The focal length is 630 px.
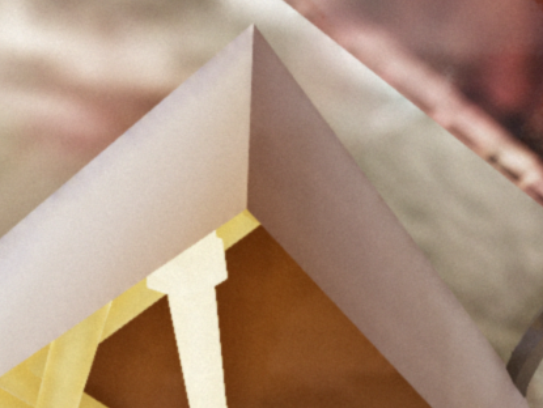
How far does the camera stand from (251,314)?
0.407ft

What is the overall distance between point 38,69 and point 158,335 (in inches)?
2.24

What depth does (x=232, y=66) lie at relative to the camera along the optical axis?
0.291 ft

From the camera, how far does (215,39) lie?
0.10m

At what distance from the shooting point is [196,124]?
84 millimetres

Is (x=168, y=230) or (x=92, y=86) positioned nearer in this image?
(x=168, y=230)

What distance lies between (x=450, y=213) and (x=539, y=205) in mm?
16

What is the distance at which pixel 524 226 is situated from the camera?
12.3 centimetres

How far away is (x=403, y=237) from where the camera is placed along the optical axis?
0.12m

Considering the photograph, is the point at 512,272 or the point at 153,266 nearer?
the point at 153,266

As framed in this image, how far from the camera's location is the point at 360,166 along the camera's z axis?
11.4 centimetres

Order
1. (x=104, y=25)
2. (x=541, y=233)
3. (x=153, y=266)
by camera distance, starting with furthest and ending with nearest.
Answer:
(x=541, y=233)
(x=104, y=25)
(x=153, y=266)

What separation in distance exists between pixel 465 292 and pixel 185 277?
0.231ft

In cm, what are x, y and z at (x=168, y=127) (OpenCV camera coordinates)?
(-1.5, -1.1, 9.2)

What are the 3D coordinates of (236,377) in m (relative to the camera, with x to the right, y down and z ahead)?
(-0.008, 0.038, 0.137)

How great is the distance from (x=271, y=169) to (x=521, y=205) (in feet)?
0.22

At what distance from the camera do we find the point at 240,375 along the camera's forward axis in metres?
0.14
